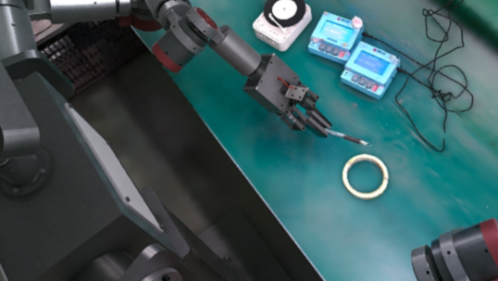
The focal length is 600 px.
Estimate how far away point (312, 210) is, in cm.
126.0
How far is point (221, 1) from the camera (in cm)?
156.9
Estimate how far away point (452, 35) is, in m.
1.427
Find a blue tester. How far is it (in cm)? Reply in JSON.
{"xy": [372, 79], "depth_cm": 133.6}
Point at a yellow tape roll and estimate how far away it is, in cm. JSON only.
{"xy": [383, 186], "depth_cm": 124.8}
